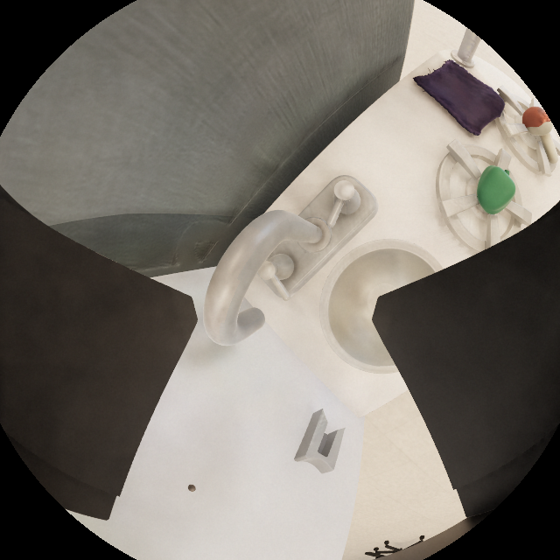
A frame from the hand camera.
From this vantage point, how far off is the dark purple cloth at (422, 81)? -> 147 mm
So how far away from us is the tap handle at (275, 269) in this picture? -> 197 mm
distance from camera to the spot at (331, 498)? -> 122 mm
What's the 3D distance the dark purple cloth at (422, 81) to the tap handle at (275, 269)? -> 308 mm
